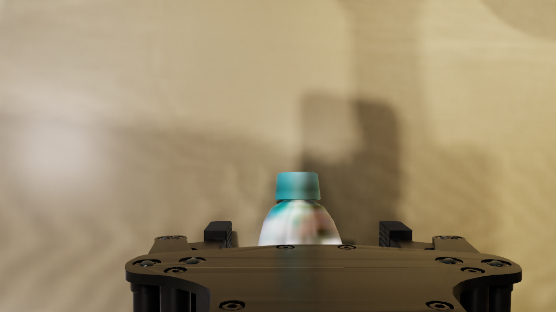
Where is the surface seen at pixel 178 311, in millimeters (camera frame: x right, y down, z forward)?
(-21, 33, 99)

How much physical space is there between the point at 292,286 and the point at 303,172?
92mm

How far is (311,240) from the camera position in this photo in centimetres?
17.7

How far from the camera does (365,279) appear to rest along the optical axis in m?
0.096

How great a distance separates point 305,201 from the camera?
0.591ft

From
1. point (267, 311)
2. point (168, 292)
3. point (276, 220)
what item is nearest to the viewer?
point (267, 311)

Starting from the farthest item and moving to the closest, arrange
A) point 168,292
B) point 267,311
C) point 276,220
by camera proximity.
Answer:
1. point 276,220
2. point 168,292
3. point 267,311

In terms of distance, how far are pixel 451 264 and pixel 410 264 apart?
0.40 inches

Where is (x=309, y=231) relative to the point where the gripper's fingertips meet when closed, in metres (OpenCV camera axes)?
(0.001, -0.005, 0.002)

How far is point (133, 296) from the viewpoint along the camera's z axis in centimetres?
10.6

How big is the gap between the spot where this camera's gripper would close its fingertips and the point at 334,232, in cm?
1.5

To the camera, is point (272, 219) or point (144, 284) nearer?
point (144, 284)

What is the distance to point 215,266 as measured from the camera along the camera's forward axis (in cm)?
10.5

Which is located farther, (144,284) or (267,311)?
(144,284)

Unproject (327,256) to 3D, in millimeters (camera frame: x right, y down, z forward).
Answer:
(12, 24, 113)

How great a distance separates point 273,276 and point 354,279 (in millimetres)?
17

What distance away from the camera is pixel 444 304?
0.272 feet

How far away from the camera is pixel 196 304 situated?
0.093 metres

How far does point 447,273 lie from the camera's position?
0.099 meters

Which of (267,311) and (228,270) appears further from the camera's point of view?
(228,270)

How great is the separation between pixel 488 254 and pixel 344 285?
0.149 ft

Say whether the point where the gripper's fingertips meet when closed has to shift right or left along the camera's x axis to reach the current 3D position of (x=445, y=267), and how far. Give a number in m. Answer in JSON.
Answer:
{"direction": "right", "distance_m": 0.027}

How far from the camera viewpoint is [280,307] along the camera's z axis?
0.262ft

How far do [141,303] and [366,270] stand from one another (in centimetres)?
5.0

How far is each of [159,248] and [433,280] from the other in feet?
0.253

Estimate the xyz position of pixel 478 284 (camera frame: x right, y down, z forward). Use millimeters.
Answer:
(42, 27, 97)
